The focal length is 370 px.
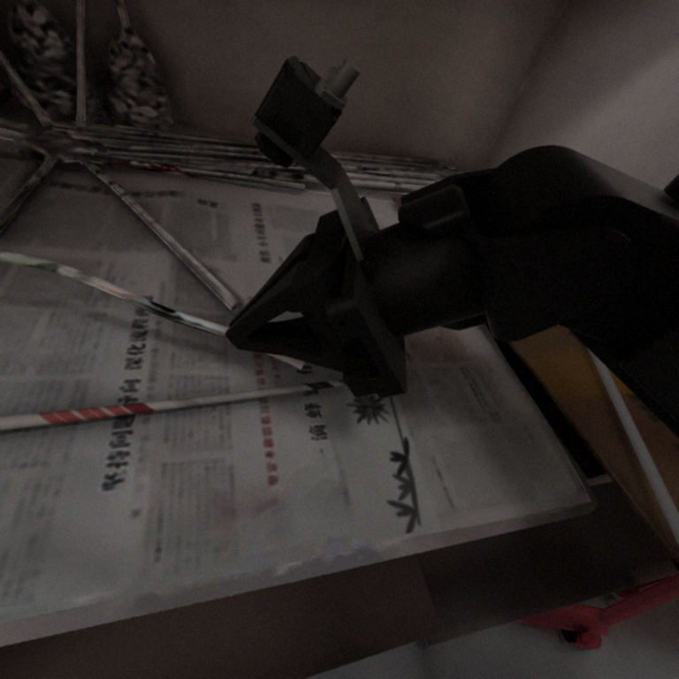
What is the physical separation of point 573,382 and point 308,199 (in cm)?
33.4

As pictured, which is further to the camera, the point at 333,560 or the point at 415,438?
the point at 415,438

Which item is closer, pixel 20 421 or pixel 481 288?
pixel 481 288

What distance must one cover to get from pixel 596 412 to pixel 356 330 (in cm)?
23.0

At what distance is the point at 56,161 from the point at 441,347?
1.271 ft

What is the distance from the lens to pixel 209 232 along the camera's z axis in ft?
1.137

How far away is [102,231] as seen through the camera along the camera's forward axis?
310mm

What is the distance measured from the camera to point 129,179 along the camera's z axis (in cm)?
37.1

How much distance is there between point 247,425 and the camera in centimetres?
22.1

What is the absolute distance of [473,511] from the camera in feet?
0.731

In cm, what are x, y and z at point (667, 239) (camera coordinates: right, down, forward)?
(12.3, -3.8, 13.9)

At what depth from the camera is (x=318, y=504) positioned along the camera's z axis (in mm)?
201

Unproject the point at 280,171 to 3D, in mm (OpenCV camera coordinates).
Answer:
(-72, -206, 454)

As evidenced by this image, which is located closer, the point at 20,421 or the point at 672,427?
the point at 672,427

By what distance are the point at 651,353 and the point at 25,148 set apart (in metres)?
0.486

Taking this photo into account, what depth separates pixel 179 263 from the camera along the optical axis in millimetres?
304

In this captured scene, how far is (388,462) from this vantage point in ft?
0.752

